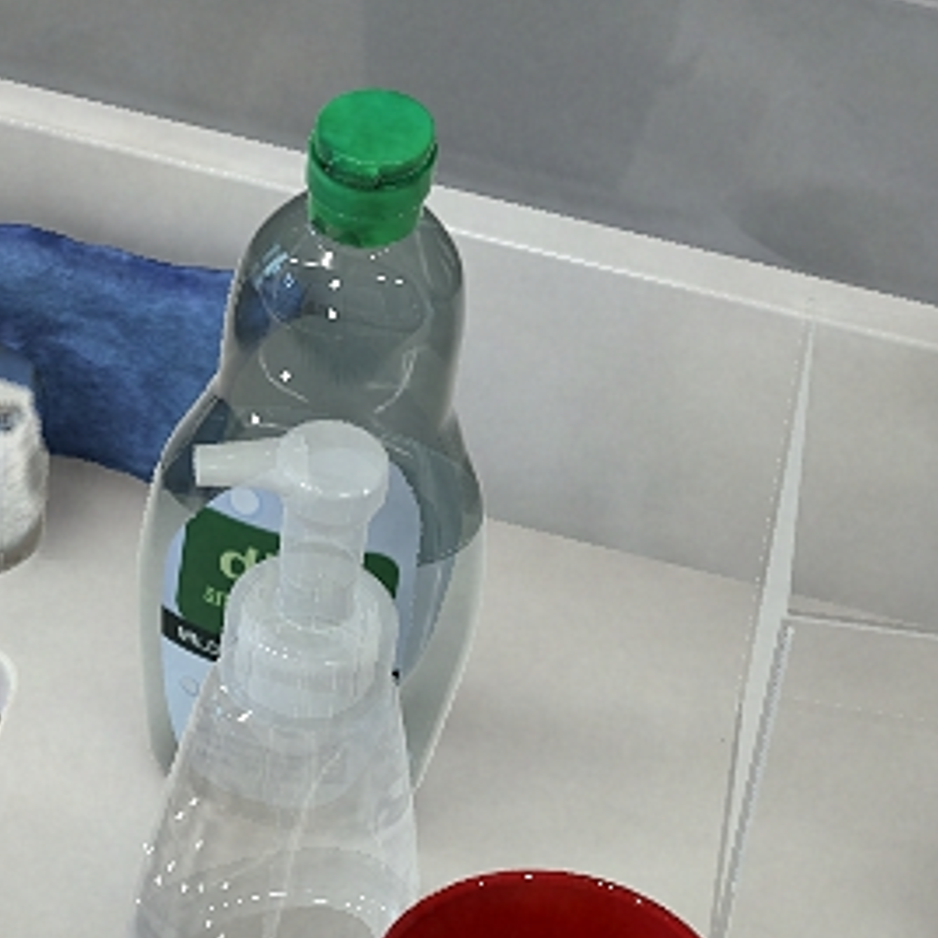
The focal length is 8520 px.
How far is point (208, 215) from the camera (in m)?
2.222
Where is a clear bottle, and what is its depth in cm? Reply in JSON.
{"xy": [243, 897], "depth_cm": 210.0}
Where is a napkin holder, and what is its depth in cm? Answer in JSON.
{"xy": [869, 491], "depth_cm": 217.0}
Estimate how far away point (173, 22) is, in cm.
219.9
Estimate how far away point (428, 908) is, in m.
2.023
